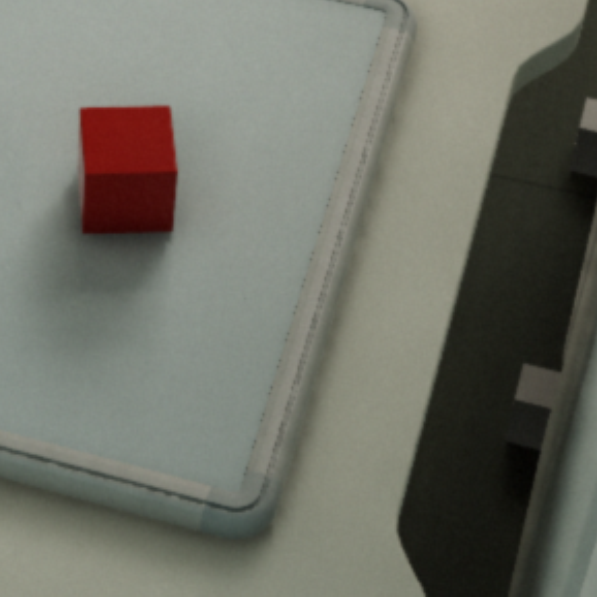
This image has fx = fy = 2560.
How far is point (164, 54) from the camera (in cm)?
150.0
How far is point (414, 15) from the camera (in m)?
1.520
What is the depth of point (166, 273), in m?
1.388
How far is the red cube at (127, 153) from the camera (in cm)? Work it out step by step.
Real size ~ 6.9 cm
Edges: (127, 107), (127, 232)
Size in the image = 232 - 107 = 125 px
Depth = focal length * real size / size in the image = 2560 * 6.9 / 125 = 141.3 cm
